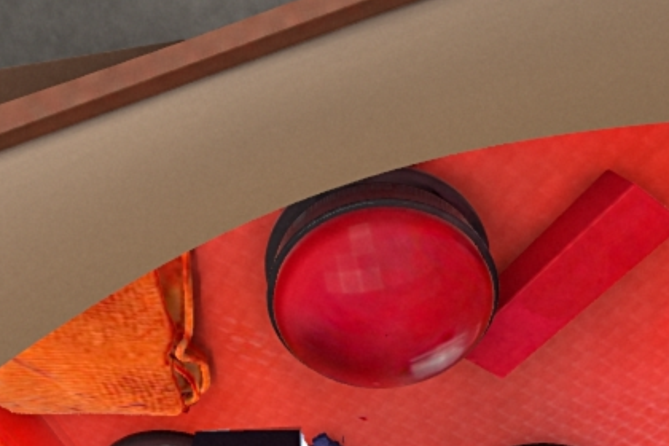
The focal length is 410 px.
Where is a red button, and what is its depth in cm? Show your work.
Pixel: (362, 266)
Edges: (271, 320), (489, 248)
Span in pixels = sqrt((489 - 271)**2 + (320 - 248)**2) = 230 px
Actual span ~ 7.2 cm
Depth = focal length * actual span / span in pixels = 410 * 7.2 / 230 = 12.8 cm
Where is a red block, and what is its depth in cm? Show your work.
Pixel: (602, 234)
Edges: (469, 361), (648, 194)
Span in pixels = sqrt((648 - 469)**2 + (361 - 194)**2) = 245 px
Actual span ~ 8.3 cm
Depth = focal length * actual span / span in pixels = 410 * 8.3 / 245 = 13.9 cm
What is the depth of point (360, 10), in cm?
17.0
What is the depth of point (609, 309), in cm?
16.4
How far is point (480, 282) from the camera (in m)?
0.124
